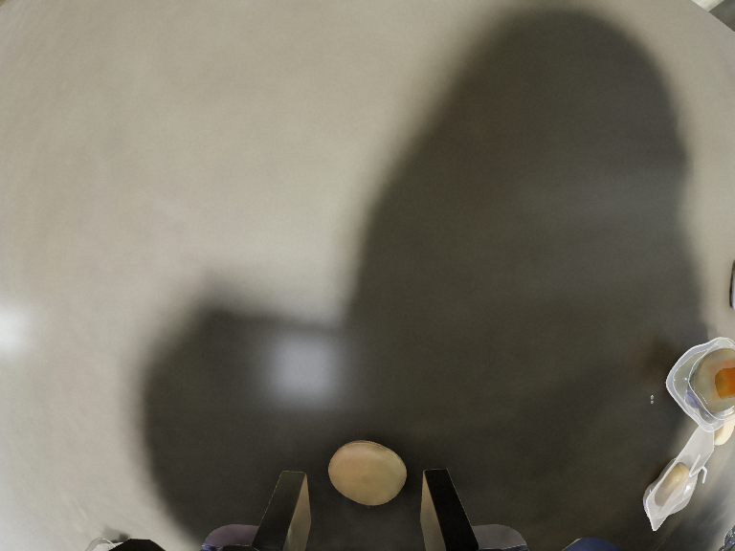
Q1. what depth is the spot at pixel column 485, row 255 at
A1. 101 mm

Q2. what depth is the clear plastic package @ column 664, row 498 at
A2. 92 mm

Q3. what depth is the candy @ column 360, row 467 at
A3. 96 mm

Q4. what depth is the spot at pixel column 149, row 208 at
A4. 100 mm

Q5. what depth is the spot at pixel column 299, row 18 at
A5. 98 mm

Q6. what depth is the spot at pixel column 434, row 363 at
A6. 102 mm

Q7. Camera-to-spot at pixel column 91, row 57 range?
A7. 98 mm

